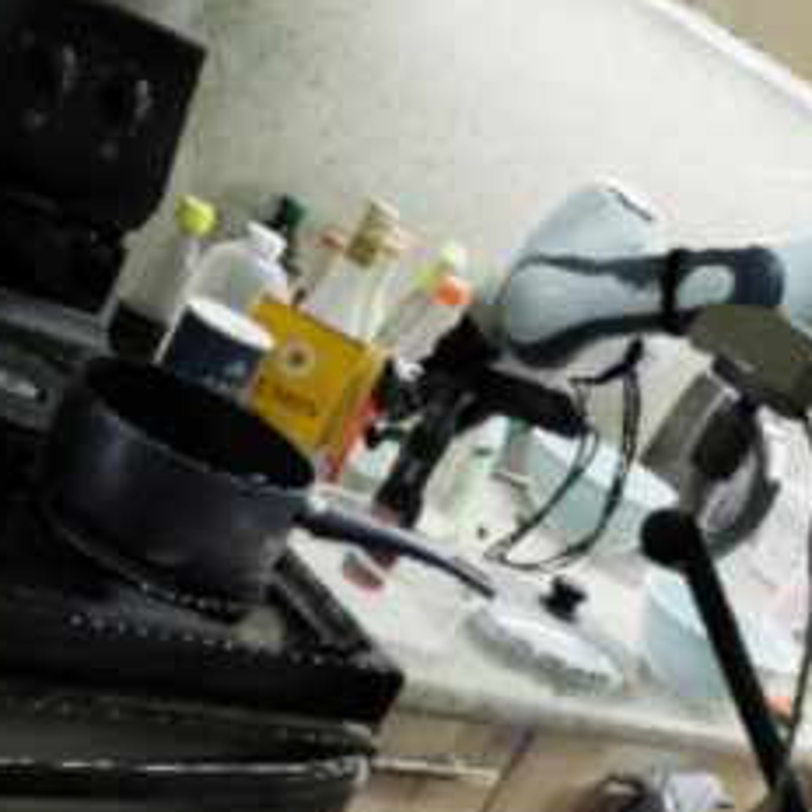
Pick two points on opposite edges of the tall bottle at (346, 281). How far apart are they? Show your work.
Actual span ≈ 9.6 cm
Opposite edges: (325, 324), (370, 234)
Span in pixels = √((370 − 325)² + (324 − 234)²) = 101 px
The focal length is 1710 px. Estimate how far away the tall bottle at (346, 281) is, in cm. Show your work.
Distance from the camera = focal length × actual span / span in pixels = 1710 × 9.6 / 101 = 162.5 cm
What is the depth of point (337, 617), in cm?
130.4
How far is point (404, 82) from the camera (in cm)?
181.7
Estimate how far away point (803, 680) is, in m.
0.79
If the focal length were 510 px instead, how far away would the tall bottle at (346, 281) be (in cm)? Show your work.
Distance from the camera = focal length × actual span / span in pixels = 510 × 9.6 / 101 = 48.5 cm
